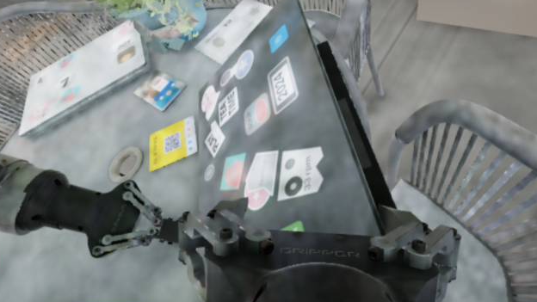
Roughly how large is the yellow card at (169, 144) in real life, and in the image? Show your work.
Actual size ≈ 9.1 cm
Edge pixels: (149, 153), (196, 133)
Size in pixels = √((196 − 149)² + (153 − 133)²) = 51 px
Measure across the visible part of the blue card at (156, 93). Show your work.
Actual size ≈ 6.8 cm
Edge pixels: (148, 103), (171, 77)
Size in pixels = √((171 − 148)² + (103 − 77)²) = 35 px
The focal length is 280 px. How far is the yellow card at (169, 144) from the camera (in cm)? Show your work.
Depth = focal length × actual size / size in pixels = 280 × 9.1 / 51 = 50.0 cm
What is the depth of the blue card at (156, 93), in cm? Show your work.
Depth = focal length × actual size / size in pixels = 280 × 6.8 / 35 = 54.4 cm
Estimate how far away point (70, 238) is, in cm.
45.1
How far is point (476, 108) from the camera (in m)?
0.370
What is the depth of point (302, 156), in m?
0.267
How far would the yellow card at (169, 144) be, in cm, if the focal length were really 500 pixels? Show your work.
Depth = focal length × actual size / size in pixels = 500 × 9.1 / 51 = 89.2 cm
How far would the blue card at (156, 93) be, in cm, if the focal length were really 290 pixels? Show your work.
Depth = focal length × actual size / size in pixels = 290 × 6.8 / 35 = 56.3 cm
